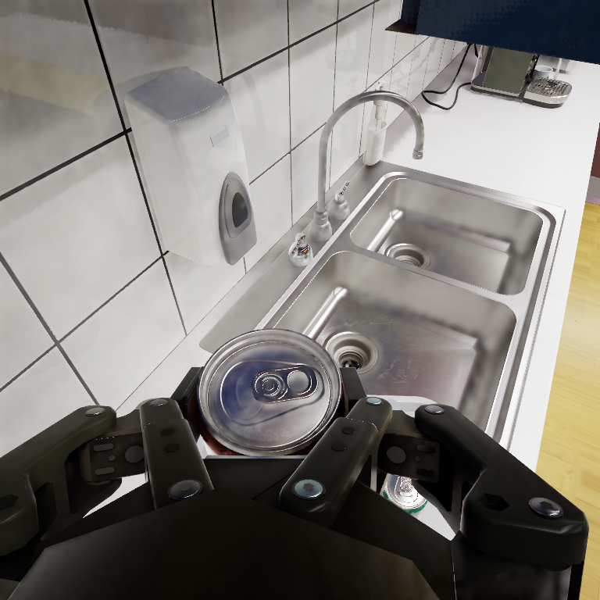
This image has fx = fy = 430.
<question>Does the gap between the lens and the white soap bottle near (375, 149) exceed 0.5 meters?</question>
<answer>yes</answer>
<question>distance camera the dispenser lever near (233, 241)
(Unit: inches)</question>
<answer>around 25.5 inches</answer>
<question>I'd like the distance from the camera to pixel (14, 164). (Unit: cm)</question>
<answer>around 43.2 centimeters</answer>
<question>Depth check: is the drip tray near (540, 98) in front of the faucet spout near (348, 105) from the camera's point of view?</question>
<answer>no</answer>
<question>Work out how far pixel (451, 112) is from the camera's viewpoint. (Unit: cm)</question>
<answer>around 155.5 centimeters</answer>
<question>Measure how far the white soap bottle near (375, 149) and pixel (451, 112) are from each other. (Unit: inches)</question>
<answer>around 20.5 inches</answer>
